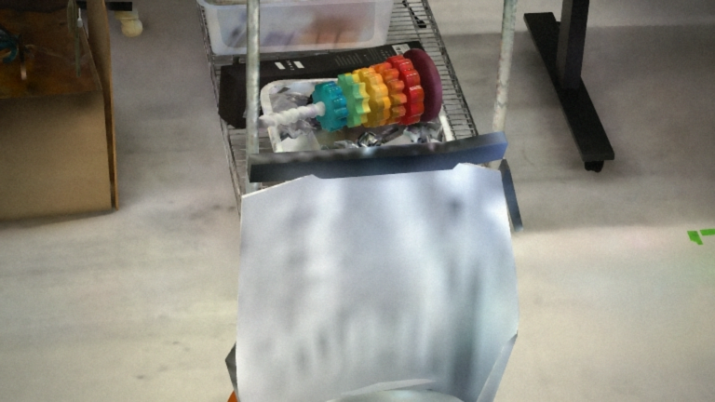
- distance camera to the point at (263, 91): 4.28 m
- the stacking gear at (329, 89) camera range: 4.12 m
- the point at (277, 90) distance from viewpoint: 4.31 m
